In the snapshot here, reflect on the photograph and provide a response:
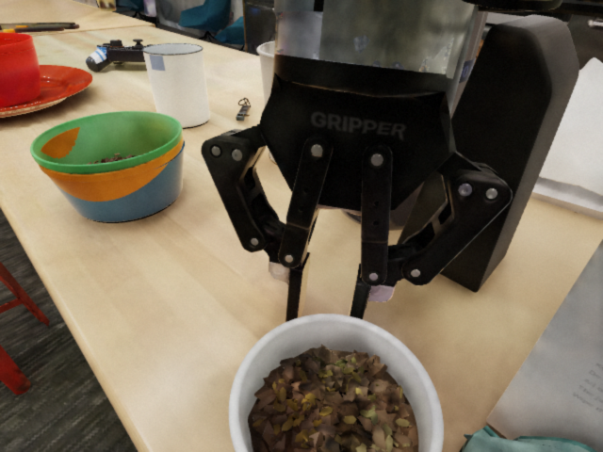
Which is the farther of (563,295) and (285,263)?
(563,295)

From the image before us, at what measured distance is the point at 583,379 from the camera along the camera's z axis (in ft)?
0.45

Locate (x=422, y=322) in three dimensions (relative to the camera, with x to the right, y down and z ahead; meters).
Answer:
(0.080, 0.064, 0.236)

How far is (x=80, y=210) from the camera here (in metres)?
0.31

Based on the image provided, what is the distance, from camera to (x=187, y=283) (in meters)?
0.26

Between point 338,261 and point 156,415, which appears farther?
point 338,261

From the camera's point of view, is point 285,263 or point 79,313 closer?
point 285,263

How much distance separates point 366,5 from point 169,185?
0.848 feet

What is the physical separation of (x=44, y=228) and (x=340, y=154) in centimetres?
28.7

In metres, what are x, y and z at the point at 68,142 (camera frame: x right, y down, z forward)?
(-0.219, -0.078, 0.333)

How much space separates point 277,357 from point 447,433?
0.10 metres

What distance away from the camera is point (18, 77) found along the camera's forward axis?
1.671 feet

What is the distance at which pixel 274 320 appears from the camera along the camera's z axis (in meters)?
0.23

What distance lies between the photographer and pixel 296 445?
13.6 cm

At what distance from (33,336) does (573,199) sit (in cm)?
166.9

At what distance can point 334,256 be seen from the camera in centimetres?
28.6

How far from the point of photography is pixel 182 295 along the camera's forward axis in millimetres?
250

